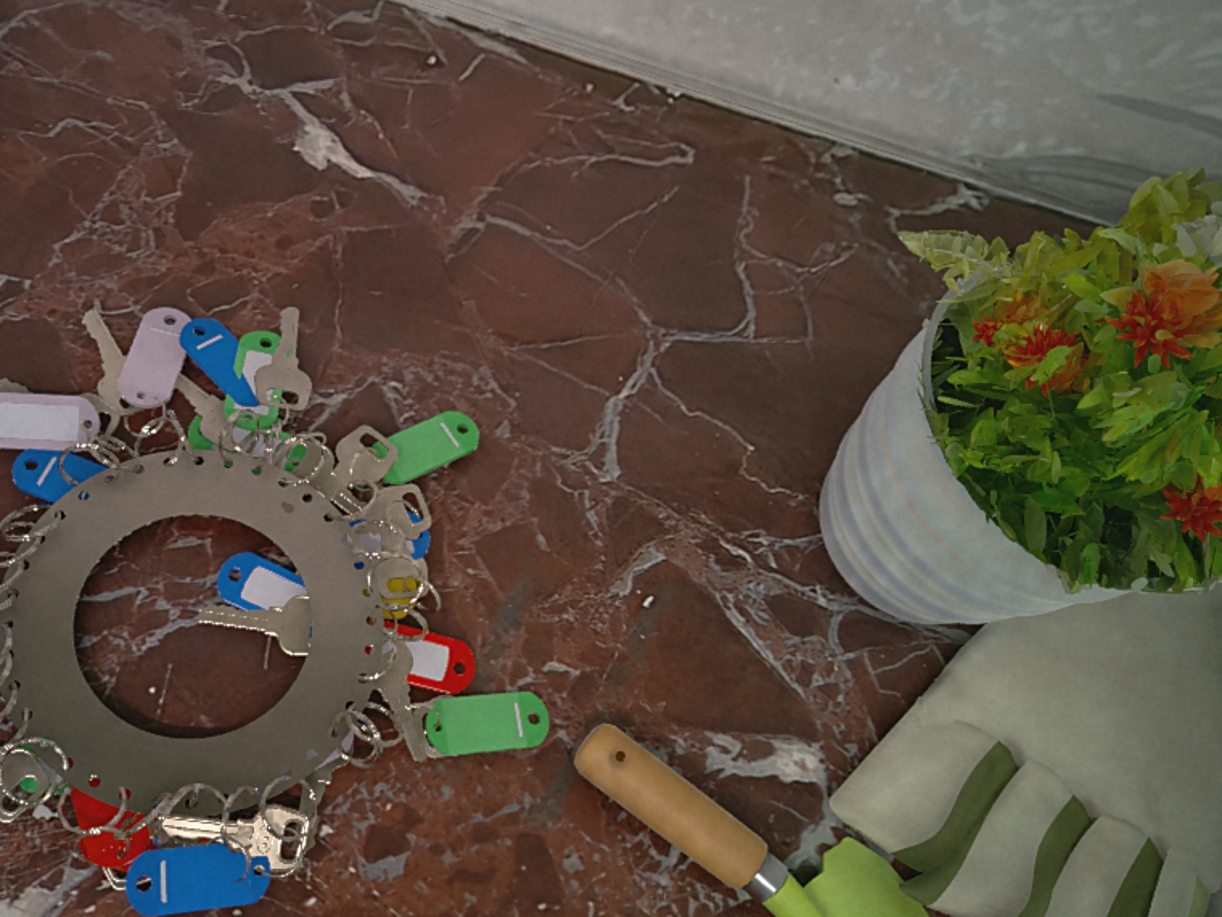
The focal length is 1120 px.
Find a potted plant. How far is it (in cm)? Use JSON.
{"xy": [1144, 398], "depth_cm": 29.7}
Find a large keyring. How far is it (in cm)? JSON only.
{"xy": [364, 660], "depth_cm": 42.1}
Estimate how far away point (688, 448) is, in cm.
49.7
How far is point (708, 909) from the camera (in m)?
0.42
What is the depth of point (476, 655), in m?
0.44
